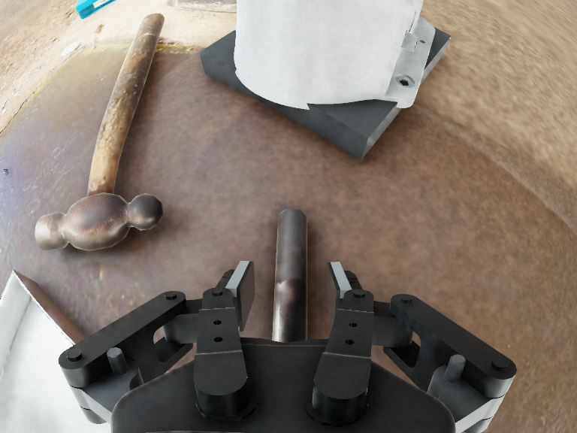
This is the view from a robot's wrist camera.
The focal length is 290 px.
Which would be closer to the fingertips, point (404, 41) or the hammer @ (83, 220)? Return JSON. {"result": "hammer @ (83, 220)"}
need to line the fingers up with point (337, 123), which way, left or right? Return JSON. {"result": "right"}
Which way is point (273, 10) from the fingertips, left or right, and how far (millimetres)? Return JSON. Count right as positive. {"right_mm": -11}
